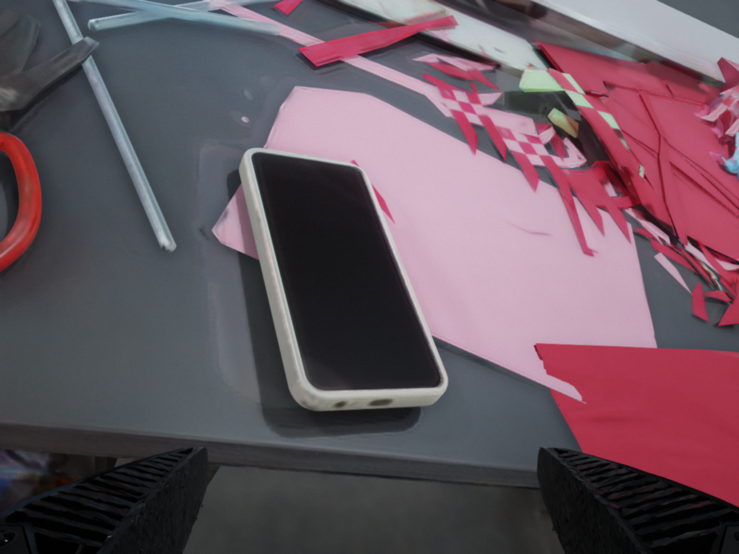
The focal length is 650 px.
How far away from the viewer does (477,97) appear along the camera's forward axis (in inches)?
22.31

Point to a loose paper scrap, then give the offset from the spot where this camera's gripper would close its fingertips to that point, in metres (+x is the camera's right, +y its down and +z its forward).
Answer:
(611, 173), offset (0.216, -0.138, 0.401)

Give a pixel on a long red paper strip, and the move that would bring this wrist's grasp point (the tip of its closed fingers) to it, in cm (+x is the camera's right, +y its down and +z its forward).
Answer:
(395, 34), offset (2.1, -25.4, 37.5)

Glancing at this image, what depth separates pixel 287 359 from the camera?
295 mm

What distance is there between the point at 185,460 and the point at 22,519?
3.7cm

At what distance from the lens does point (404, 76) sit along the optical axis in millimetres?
538

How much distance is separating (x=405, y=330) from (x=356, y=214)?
8.3 centimetres

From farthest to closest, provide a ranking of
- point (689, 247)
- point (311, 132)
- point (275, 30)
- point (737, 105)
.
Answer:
point (737, 105), point (689, 247), point (275, 30), point (311, 132)

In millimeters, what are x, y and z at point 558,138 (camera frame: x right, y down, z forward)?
(169, -124, 585)

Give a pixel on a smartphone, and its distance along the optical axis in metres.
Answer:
(309, 268), 0.333 metres

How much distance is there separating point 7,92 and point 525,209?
342mm

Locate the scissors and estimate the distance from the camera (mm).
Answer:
(33, 83), 343 mm

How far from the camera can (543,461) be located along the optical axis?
166 millimetres

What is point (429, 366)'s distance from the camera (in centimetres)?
32.3

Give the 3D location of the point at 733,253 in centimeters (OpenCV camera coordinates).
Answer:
(32.0, -2.1, 57.5)

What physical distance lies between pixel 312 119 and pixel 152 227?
6.20 inches

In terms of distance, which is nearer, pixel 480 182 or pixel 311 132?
pixel 311 132

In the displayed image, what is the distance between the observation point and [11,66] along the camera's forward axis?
347 mm

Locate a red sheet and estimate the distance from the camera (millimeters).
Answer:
(592, 78), 660 millimeters

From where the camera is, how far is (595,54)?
0.72 m

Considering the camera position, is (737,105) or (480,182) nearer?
(480,182)

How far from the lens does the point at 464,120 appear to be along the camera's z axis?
534mm
